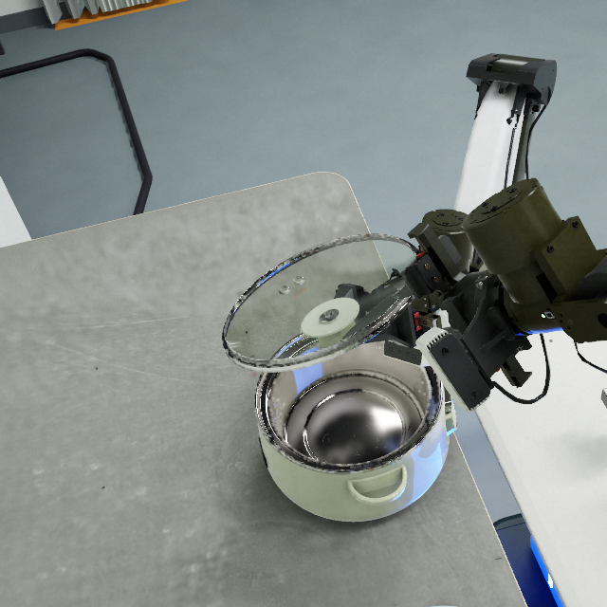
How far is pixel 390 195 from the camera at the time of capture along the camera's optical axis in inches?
104.43

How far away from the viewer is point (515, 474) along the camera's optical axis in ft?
3.50

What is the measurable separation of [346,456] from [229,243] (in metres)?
0.53

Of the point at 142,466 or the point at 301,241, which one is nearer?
the point at 142,466

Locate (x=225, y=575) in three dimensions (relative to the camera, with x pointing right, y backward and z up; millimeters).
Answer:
(-98, -1022, -339)

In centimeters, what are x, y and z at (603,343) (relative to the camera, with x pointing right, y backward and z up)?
(43.4, -118.6, -5.8)

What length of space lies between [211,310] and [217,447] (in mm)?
269

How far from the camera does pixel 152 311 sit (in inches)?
53.50

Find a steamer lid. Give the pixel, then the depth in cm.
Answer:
(336, 279), 94.8 cm

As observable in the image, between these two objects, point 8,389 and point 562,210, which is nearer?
point 8,389

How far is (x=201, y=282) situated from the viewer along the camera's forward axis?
54.82 inches

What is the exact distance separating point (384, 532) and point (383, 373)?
0.22 m

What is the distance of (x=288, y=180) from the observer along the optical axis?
61.16 inches

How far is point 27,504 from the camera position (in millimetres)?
1131

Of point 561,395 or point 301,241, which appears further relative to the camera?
point 301,241

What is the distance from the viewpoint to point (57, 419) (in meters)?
1.23

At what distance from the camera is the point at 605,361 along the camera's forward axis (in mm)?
1164

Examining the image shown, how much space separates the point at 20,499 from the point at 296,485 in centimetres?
41.1
